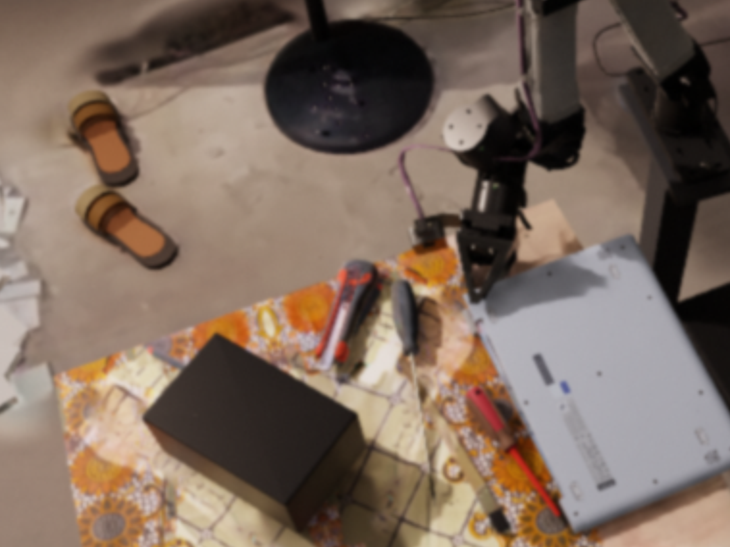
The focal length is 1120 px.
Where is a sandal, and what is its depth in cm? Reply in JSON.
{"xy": [93, 207], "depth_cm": 251.8}
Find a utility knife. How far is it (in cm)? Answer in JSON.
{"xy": [341, 332], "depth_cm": 134.0}
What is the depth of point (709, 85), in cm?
134.5
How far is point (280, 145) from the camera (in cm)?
266.8
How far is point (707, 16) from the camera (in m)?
2.857
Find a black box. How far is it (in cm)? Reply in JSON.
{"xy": [214, 418], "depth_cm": 121.0}
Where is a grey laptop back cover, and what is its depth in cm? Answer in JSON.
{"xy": [573, 334], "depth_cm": 131.0}
